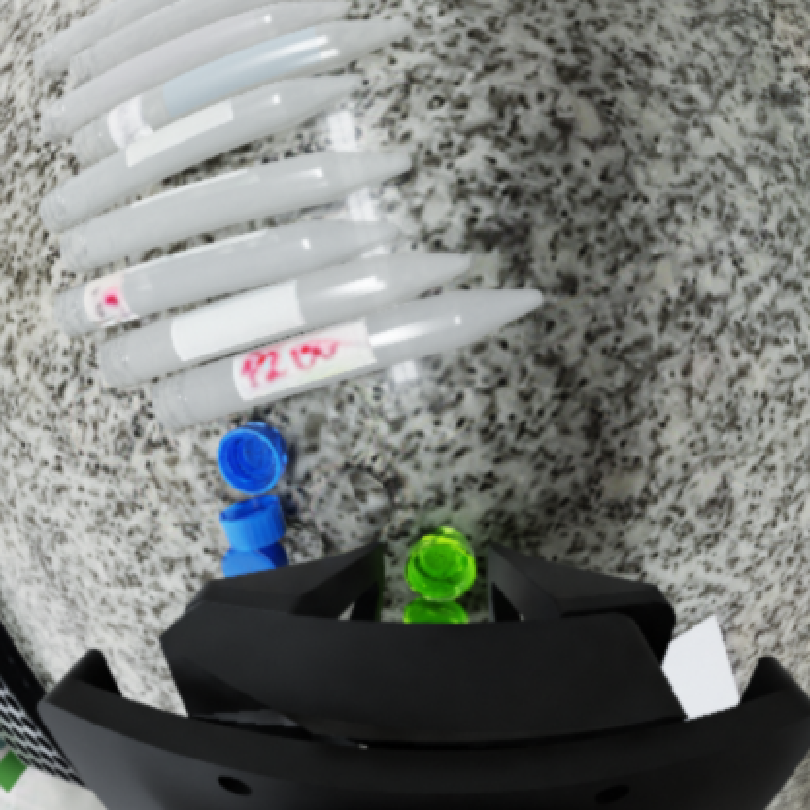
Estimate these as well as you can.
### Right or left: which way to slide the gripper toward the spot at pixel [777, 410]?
Right.

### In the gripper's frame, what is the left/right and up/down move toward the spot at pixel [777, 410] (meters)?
Right: 0.125 m, up: 0.044 m.

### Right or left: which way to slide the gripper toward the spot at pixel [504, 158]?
Right.

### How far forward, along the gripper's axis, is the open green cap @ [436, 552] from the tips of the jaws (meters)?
0.007 m.

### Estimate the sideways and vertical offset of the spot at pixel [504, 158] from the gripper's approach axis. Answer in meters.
Right: 0.020 m, up: 0.122 m.

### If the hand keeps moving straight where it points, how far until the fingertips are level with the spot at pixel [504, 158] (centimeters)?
0.8 cm.

